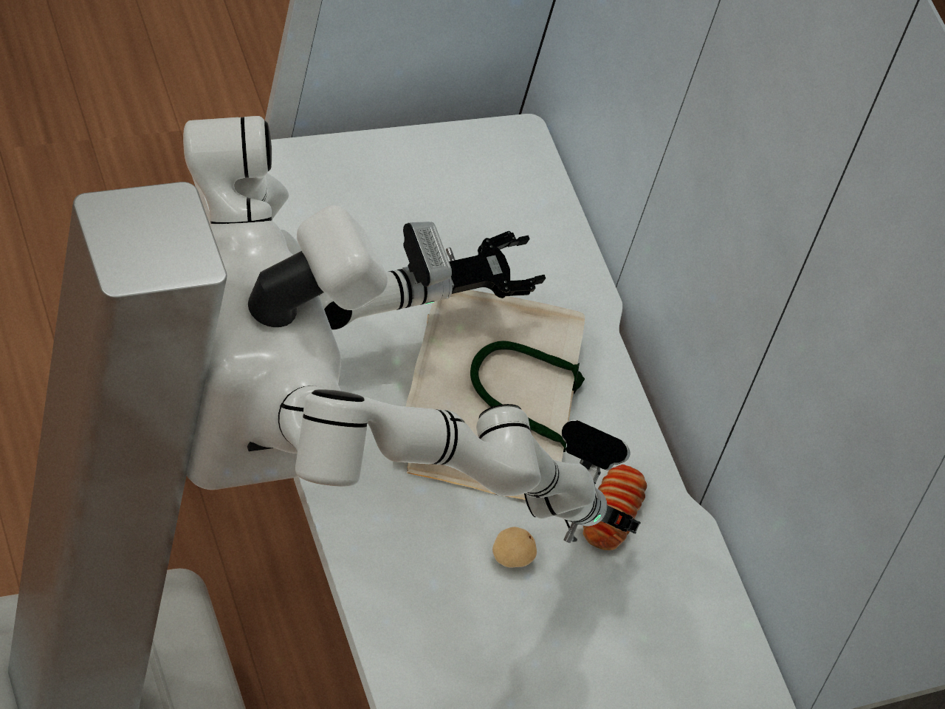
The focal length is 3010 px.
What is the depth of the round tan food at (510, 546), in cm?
434.0
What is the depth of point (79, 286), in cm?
374.2
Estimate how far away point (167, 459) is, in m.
3.940
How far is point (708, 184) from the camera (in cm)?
435.1
